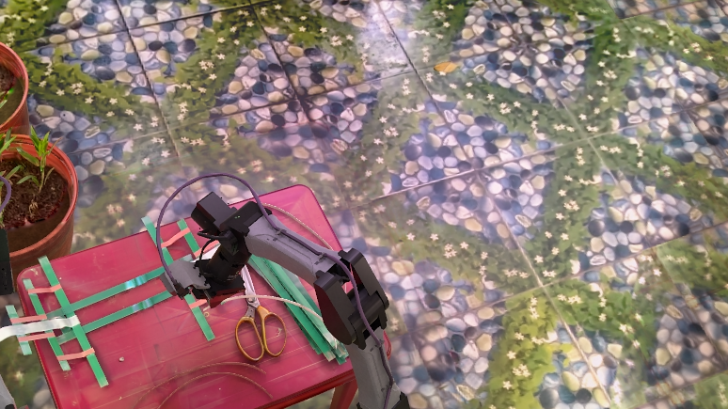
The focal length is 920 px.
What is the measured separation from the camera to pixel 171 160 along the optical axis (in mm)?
2581

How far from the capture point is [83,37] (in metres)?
2.76

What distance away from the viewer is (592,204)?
2.74 m

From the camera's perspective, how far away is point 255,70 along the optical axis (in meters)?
2.81

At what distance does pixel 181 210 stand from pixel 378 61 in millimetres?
827

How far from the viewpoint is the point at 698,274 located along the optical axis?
2672 millimetres

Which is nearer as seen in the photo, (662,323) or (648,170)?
(662,323)

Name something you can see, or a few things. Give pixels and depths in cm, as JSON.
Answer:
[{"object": "green strip", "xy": [324, 348], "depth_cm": 178.9}]

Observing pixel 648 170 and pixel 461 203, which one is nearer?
pixel 461 203

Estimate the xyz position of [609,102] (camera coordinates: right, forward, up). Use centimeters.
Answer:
(78.7, 296.8, 32.8)

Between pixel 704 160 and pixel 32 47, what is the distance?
2.09 metres

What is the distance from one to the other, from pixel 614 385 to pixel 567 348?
0.15 metres

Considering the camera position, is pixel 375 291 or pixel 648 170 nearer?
pixel 375 291

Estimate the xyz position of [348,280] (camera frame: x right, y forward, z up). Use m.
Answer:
(-0.024, 1.417, -0.118)

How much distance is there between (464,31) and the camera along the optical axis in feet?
9.95

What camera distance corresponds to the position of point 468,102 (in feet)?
9.43

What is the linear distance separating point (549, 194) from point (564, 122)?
0.935 ft

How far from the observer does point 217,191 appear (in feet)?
8.37
